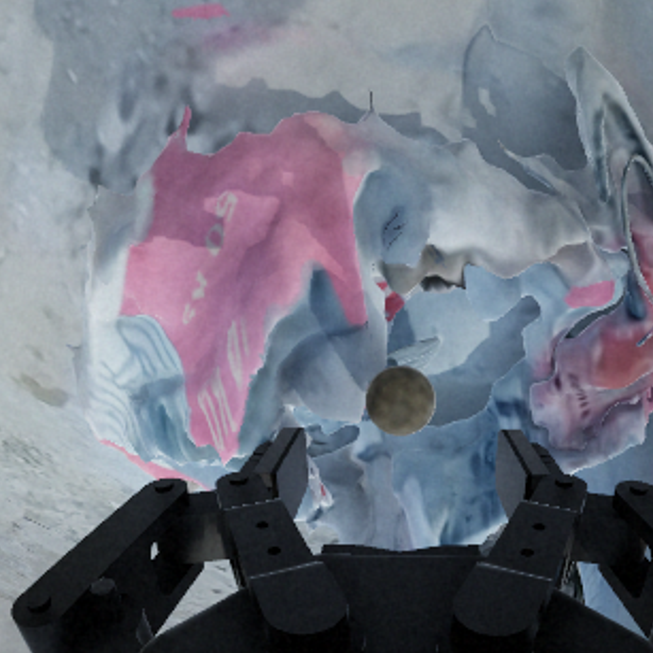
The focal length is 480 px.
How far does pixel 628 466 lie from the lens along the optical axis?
17.27 inches

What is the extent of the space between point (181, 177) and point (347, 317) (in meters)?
0.128

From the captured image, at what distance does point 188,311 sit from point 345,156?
132 mm

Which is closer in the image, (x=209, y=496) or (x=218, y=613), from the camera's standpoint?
(x=218, y=613)

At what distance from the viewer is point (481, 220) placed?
27.0cm

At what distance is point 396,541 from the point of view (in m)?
0.423

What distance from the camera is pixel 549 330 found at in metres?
0.365

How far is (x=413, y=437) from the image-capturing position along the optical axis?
1.554 feet

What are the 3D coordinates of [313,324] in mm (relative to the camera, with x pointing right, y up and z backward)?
(-7, 1, -254)

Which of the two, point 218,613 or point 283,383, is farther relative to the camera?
point 283,383

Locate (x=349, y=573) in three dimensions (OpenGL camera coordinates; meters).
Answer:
(0.003, -0.043, -0.077)

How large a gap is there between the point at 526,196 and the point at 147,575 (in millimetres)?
298

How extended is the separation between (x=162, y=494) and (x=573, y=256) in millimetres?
298

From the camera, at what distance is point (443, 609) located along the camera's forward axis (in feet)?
0.212

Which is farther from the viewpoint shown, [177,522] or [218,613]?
[177,522]

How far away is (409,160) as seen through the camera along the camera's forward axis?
27.8 cm

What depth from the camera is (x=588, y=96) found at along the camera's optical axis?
0.226 metres

